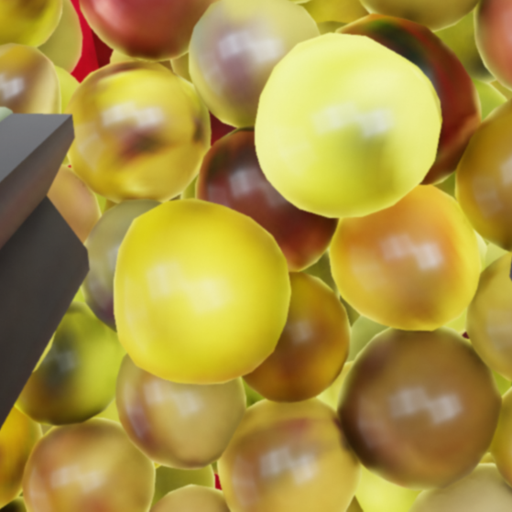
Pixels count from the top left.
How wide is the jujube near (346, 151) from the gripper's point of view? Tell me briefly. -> 0.033 metres
